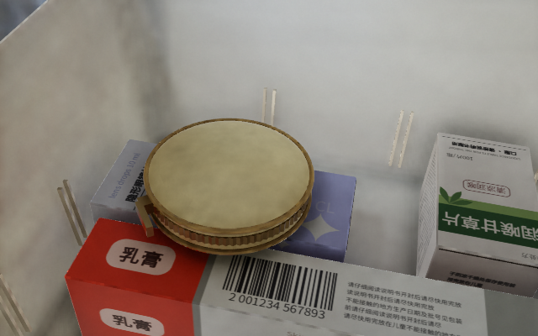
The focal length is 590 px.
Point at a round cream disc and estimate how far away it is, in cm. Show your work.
Pixel: (211, 186)
Edge pixels: (144, 165), (310, 206)
Size in pixels = √((310 − 144)² + (206 − 165)²) = 171 px
Real size ≈ 5.3 cm
Depth = focal length × real size / size in pixels = 590 × 5.3 / 171 = 18.3 cm
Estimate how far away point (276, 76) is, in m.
0.24
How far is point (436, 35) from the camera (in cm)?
21.7
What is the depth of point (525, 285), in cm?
18.7
